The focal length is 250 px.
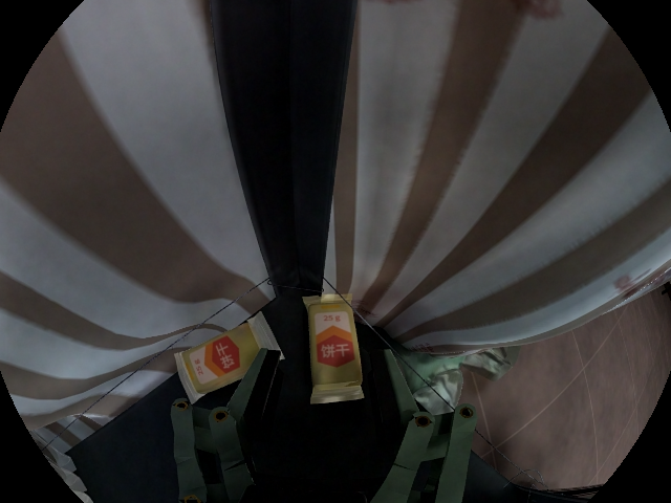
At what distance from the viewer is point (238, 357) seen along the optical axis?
0.531 ft

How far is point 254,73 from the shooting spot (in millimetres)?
64

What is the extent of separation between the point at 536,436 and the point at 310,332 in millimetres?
920

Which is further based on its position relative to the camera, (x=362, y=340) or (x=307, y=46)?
(x=362, y=340)

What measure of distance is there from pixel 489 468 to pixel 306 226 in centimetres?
27.8

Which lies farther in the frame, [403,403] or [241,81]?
[403,403]

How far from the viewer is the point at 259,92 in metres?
0.071

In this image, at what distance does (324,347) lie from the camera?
0.173m

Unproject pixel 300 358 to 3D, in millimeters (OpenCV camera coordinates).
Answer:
(-29, 89, 190)

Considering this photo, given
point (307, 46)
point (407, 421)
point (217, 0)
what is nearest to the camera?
point (217, 0)

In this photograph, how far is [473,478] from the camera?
13.2cm

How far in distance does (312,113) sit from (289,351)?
7.00 inches

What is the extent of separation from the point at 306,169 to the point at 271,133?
2.3 centimetres

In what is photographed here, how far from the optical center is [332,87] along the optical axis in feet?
0.211

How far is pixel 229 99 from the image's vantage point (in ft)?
0.215

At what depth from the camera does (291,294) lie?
219mm

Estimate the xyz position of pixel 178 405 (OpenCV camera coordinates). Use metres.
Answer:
(-0.067, 0.065, 0.075)
